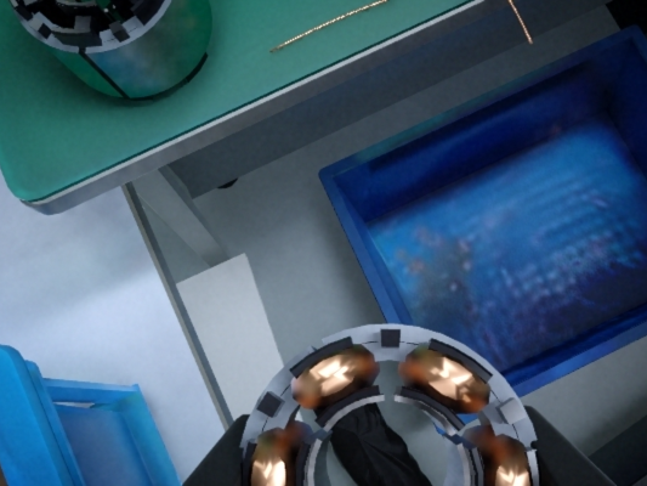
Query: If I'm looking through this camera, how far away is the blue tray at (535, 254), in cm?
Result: The blue tray at (535, 254) sits about 105.8 cm away.
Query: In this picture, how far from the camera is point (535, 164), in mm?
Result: About 1083 mm from the camera.
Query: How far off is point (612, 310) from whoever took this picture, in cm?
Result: That's 103.7 cm.
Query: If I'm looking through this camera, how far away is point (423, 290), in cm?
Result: I'd say 105.7 cm.
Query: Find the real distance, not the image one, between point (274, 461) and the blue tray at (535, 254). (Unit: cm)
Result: Approximately 101.7 cm.
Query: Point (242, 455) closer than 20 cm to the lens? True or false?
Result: True
